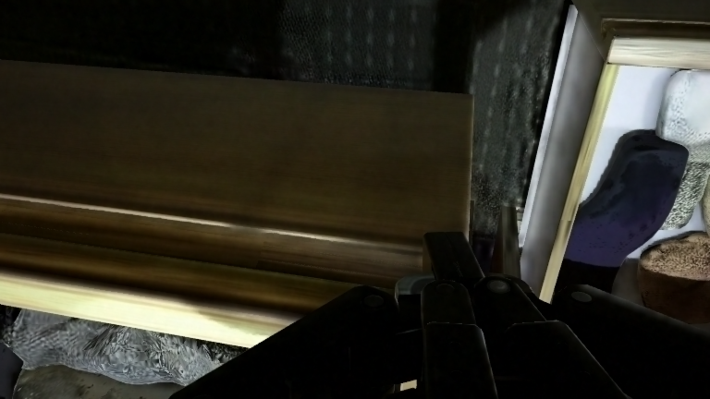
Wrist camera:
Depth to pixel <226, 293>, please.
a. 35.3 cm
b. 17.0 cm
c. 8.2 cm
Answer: b
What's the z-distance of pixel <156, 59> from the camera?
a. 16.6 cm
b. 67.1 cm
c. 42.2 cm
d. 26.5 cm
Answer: b
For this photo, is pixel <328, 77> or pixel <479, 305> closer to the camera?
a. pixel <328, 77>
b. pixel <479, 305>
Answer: b
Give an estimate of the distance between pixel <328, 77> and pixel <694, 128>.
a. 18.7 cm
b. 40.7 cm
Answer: b
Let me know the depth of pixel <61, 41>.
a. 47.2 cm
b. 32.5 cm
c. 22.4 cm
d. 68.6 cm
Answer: d
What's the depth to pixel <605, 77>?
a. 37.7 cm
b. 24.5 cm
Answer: a
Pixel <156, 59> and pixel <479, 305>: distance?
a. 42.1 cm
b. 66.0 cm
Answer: b
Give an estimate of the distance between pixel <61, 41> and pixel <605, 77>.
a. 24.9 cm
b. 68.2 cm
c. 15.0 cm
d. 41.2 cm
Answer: b
